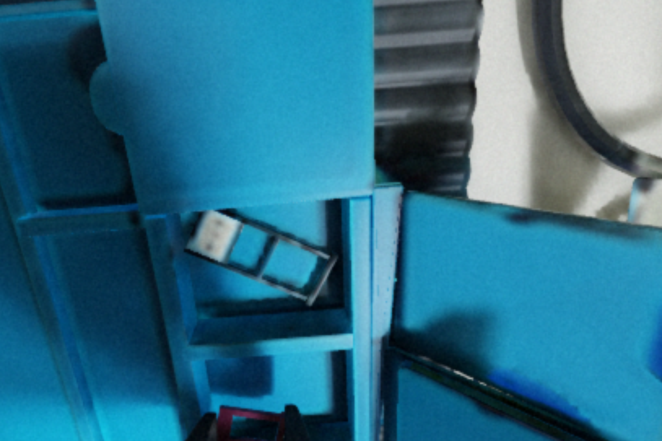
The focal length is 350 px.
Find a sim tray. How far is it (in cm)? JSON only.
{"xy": [228, 225], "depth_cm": 9.0}
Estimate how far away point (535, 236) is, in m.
0.06
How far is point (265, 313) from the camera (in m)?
0.10
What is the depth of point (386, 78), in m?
0.09
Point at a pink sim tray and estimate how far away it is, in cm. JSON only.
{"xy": [223, 427], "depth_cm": 9.5}
